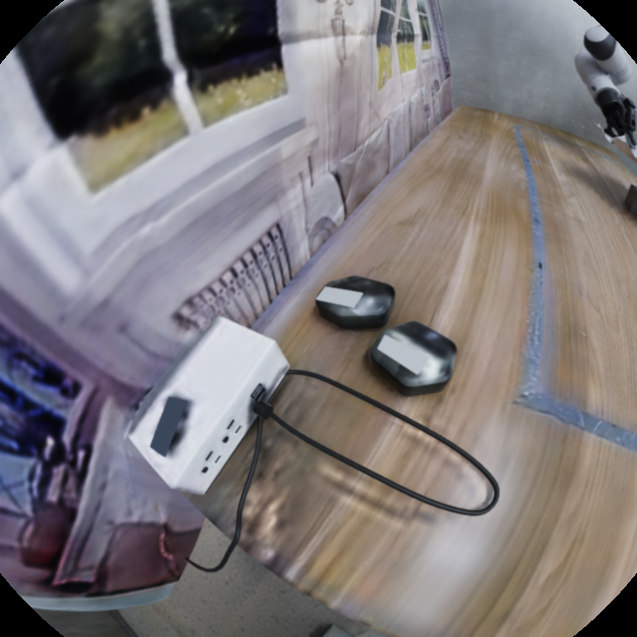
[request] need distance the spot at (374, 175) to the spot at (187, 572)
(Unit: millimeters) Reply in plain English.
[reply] In the real scene, the spot at (374, 175) and the spot at (187, 572) are separated by 1421 millimeters, point to point.
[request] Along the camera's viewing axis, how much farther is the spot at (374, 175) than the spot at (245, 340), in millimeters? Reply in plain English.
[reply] Depth-wise, the spot at (374, 175) exceeds the spot at (245, 340) by 210 millimeters.
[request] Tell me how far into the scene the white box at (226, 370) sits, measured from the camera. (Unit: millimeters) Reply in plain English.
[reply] The white box at (226, 370) appears at a camera distance of 207 millimeters.
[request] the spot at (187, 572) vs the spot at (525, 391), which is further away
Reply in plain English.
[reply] For the spot at (187, 572) versus the spot at (525, 391), the deeper object is the spot at (187, 572).
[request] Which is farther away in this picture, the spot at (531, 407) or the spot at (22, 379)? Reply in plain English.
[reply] Of the spot at (531, 407) and the spot at (22, 379), the more remote from the camera is the spot at (531, 407).
